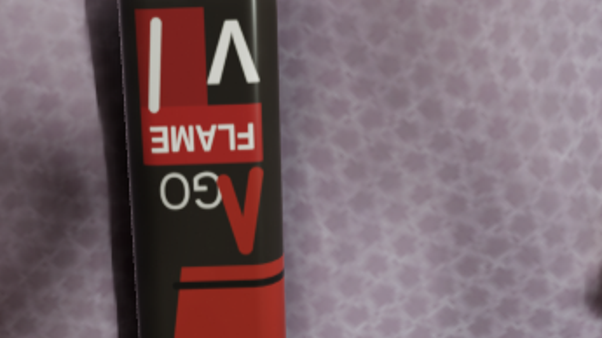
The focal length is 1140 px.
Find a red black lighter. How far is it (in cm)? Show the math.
Position in the image: (187, 211)
Opposite edges: (131, 205), (282, 200)
Span in pixels = √((282 − 131)² + (205 − 200)²) = 151 px
Real span ≈ 2.3 cm
Depth = focal length × real span ÷ span in pixels = 1140 × 2.3 ÷ 151 = 17.4 cm
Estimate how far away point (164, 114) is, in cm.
17.1
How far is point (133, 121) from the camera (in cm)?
17.3
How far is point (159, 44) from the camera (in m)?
0.168
